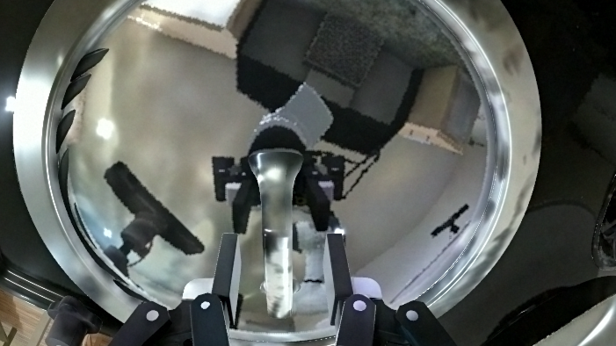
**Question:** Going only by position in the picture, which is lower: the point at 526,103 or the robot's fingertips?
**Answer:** The robot's fingertips are lower in the picture.

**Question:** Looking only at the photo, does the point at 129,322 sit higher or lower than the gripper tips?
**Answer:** The point at 129,322 is lower in the photo.

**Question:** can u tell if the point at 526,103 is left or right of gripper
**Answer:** The lateral correction needed for the point at 526,103 is to the right.

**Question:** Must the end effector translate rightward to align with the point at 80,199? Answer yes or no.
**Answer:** no

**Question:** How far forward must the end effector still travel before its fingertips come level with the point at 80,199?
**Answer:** Counting only the direction the gripper points, the point at 80,199 is ahead of the jaw tips by 2.3 centimeters.

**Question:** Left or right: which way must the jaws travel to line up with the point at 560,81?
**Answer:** The point at 560,81 lies to the gripper's right.

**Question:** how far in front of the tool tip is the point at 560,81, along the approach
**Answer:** Along where the gripper points, the separation between its tips and the point at 560,81 is 4.2 centimeters.

